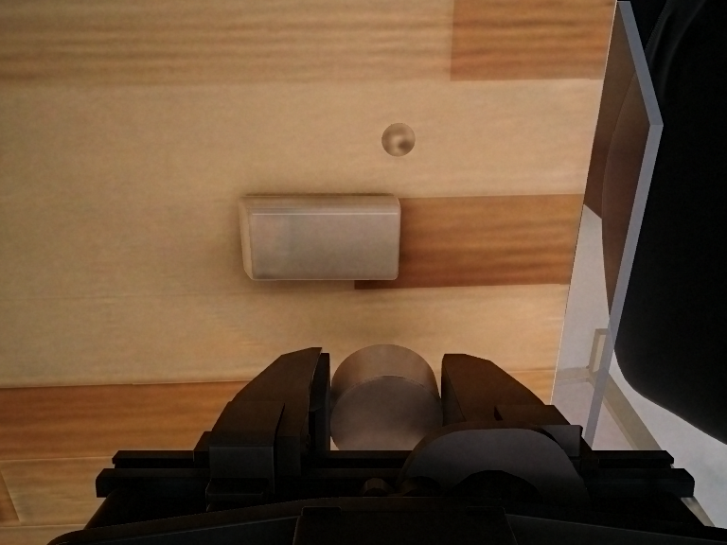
### the pale wooden block seen at column 326, row 240 vs pixel column 142, row 437, which is further away
Pixel column 142, row 437.

### The pale wooden block seen at column 326, row 240 from pixel column 428, row 535, distance in mm?
Approx. 92 mm.

### Camera-to-pixel column 428, row 535 range in mm?
Approx. 73 mm.

### Taking depth into account, what's the distance between pixel column 512, row 410 and pixel column 142, row 437 in mm?
Approx. 139 mm.

### how far is it pixel column 162, row 444 to pixel column 503, row 497
I need it in mm.
Approx. 137 mm.

### Out of pixel column 503, row 497 and pixel column 162, row 444, which one is the farther away?
Pixel column 162, row 444.

### Which has the larger depth value, pixel column 512, row 410 or pixel column 551, row 310?
Pixel column 551, row 310.

### Give an estimate of the distance between pixel column 551, row 310 and pixel column 1, row 33. I need it in mm.
Approx. 165 mm.

